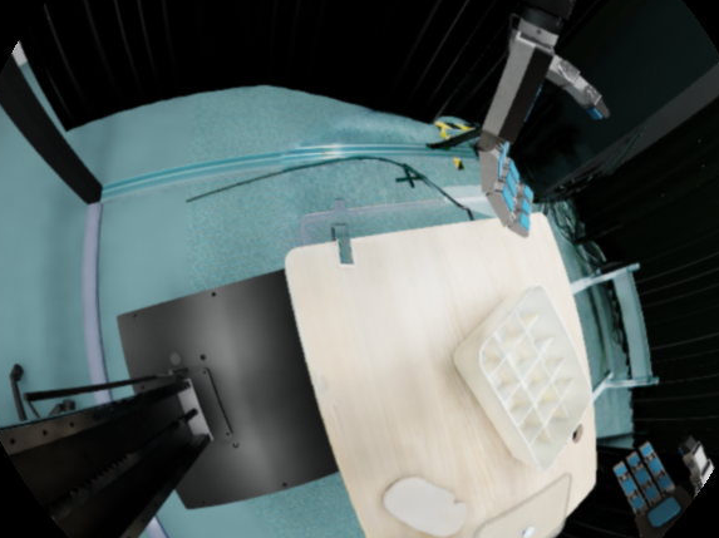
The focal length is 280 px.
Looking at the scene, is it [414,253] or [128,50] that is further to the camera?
[128,50]

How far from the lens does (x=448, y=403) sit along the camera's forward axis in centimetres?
39.0

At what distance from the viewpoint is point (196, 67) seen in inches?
38.14

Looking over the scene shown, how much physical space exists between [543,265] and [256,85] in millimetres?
1543

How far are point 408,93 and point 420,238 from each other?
117.6 centimetres

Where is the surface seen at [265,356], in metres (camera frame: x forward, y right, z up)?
(0.594, -0.213, -0.200)

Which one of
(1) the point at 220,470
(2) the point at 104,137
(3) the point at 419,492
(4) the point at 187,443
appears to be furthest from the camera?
(2) the point at 104,137

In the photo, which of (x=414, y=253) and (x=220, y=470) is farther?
(x=220, y=470)

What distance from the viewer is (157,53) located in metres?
0.78

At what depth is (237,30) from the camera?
2.847 ft

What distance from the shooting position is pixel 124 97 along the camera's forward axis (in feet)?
2.95

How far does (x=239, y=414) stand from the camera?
54.0cm

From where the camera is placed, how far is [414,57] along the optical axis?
104.7cm

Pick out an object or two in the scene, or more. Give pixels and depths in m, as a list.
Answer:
- beige rounded slab [418, 511]: 0.318 m
- table clamp [336, 230]: 0.414 m
- clear box lid [536, 524]: 0.347 m
- cream divided box [523, 395]: 0.384 m

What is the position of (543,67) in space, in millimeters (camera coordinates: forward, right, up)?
(162, 161, 174)

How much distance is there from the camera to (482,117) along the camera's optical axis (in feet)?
5.08

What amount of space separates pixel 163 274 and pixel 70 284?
0.50 m

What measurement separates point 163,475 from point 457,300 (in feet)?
1.73
